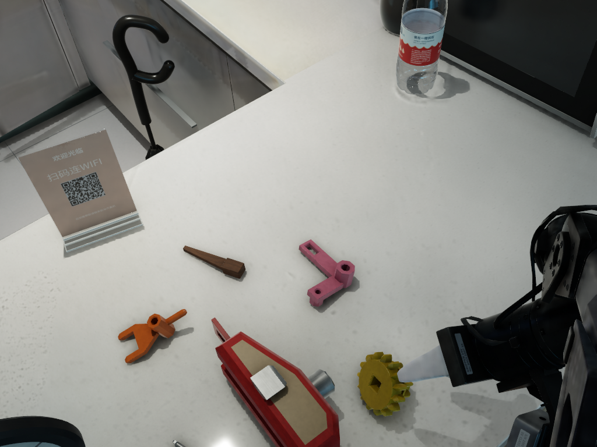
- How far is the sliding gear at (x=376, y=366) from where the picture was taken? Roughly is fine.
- 26 inches
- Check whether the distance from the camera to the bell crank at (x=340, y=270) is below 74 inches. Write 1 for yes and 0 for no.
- 1
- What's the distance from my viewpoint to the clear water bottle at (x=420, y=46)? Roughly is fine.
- 36 inches
